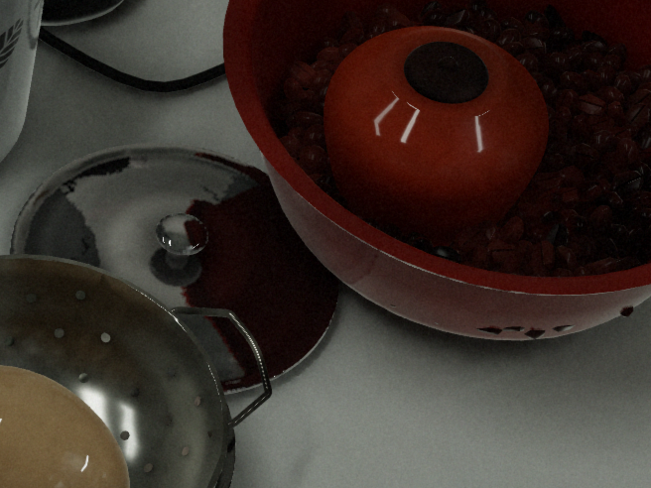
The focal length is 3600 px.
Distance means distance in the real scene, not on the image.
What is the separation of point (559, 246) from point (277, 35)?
0.340 feet

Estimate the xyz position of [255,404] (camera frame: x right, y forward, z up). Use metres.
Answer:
(-0.018, 0.945, -0.042)

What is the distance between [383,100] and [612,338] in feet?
0.324

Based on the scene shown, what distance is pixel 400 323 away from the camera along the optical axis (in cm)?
101.8

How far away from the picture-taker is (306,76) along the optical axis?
1047 mm

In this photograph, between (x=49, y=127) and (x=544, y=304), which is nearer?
(x=544, y=304)

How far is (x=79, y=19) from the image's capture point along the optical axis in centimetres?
107.2

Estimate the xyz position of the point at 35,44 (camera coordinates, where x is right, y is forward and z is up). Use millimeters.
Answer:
(-81, 1010, 56)

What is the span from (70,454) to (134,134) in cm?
16.8

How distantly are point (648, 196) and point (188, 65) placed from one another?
0.478ft

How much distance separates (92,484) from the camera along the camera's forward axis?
904 mm

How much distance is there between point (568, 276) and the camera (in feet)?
3.290

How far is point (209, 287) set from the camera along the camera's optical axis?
3.284 ft

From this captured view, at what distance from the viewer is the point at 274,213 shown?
1.028m

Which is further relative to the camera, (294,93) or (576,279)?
(294,93)

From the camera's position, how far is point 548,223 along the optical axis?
1013 millimetres
